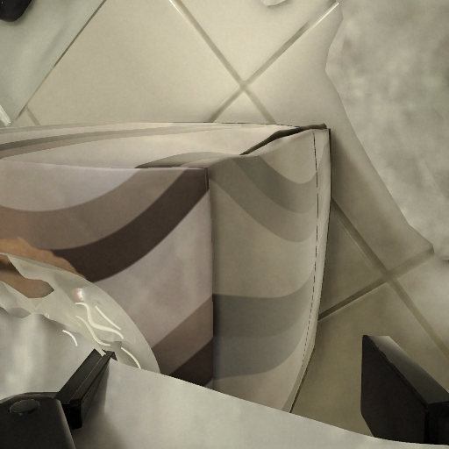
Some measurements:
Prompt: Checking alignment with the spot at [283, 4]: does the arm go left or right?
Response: right

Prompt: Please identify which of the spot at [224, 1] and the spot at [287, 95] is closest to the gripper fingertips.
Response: the spot at [287, 95]

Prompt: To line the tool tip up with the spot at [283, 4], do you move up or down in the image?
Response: up

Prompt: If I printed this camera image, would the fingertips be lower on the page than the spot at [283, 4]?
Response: yes

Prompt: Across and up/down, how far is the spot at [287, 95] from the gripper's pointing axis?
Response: right by 0.9 inches, up by 3.5 inches

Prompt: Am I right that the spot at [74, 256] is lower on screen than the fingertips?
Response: no

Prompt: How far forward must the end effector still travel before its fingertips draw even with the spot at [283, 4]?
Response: 3.3 inches

